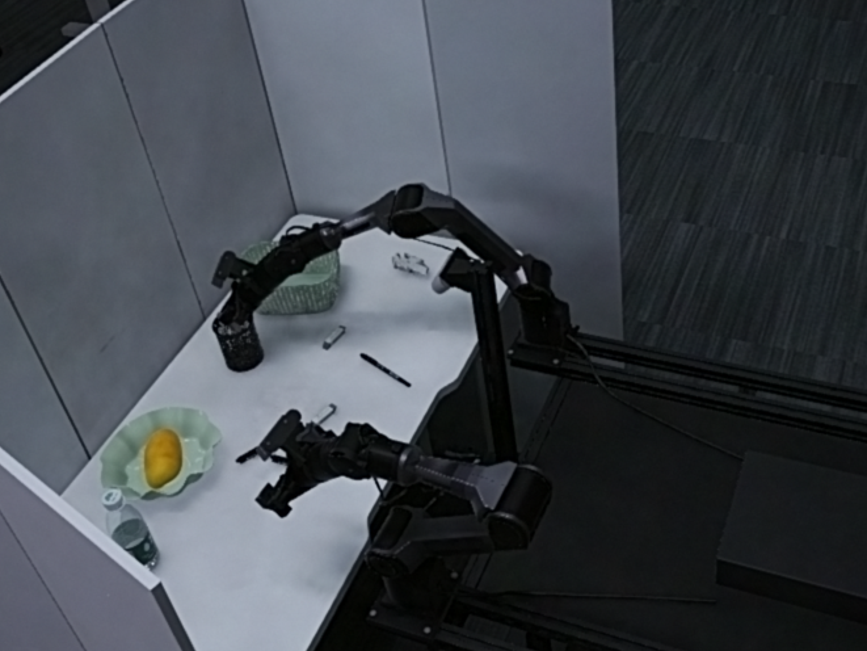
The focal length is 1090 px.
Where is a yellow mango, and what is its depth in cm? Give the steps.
Pixel: (168, 466)
Endpoints: (163, 429), (163, 486)
Size in the image = 486 - 429 = 57 px
Real size: about 11.0 cm
Distance = focal length * real size / size in the image = 1090 * 11.0 / 57 = 210.4 cm
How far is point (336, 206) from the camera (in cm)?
255.8
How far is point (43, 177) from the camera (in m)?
1.84
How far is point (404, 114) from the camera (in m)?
2.30
